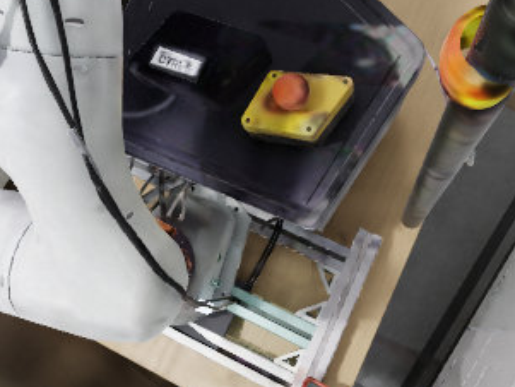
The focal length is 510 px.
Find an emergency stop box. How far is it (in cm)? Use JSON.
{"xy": [301, 101], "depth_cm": 55.8}
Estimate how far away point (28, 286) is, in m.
0.419
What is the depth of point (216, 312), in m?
0.780
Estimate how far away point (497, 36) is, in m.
0.215
